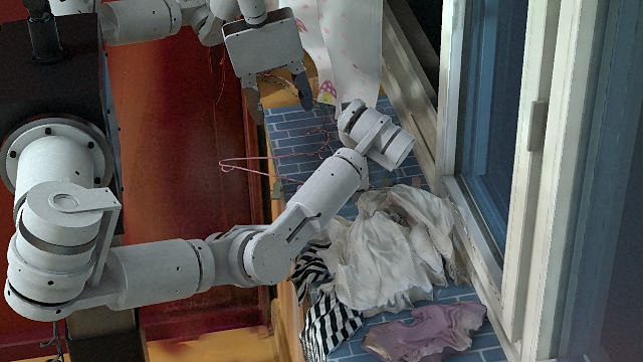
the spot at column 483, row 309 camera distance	1.99 m
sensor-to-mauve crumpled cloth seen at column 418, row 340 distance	1.93 m
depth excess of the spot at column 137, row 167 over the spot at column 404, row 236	0.74 m
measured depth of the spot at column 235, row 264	1.67 m
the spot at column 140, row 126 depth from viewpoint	2.73 m
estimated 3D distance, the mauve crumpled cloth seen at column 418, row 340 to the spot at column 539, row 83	0.59 m
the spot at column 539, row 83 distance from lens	1.57 m
